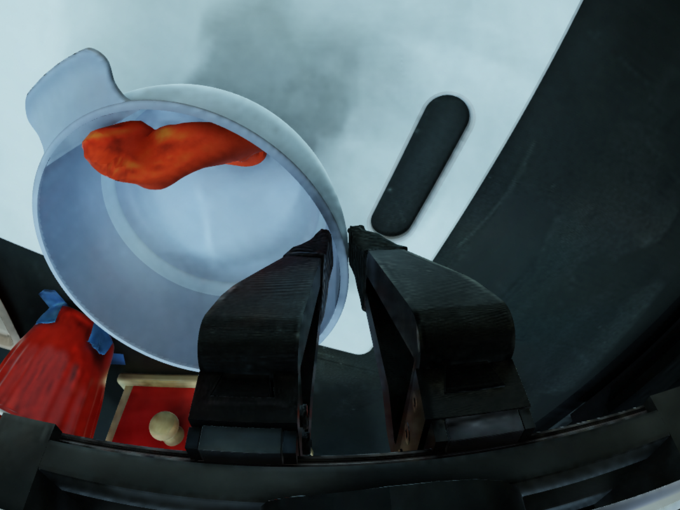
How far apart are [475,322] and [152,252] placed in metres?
0.163

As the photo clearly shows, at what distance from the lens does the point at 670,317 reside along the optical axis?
0.265m

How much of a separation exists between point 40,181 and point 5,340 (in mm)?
310

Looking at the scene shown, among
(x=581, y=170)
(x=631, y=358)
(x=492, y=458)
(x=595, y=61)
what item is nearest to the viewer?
(x=492, y=458)

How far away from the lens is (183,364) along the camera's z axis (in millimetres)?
168

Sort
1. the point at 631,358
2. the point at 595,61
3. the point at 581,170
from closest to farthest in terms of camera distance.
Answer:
the point at 595,61
the point at 581,170
the point at 631,358

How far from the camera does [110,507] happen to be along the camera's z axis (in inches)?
2.77

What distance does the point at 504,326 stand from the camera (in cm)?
7.5

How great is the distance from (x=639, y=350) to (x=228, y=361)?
1.200 ft

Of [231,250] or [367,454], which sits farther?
[231,250]

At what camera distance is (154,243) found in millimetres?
188

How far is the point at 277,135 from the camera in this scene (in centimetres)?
10.9

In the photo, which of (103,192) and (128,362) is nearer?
(103,192)

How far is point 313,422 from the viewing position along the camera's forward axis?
1.155ft

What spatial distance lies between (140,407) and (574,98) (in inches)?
14.31

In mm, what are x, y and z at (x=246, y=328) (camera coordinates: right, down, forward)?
(-17, 14, 74)

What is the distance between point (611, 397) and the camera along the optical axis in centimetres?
28.6

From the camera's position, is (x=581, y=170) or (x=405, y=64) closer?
(x=405, y=64)

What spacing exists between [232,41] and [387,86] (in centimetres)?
6.8

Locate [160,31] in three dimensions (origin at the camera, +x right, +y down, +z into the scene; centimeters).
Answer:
(-7.6, -9.5, 14.6)

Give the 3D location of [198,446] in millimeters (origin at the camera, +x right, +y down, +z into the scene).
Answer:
(-23, 32, 61)

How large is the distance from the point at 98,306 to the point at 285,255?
3.89 inches

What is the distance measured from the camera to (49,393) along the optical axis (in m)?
0.204
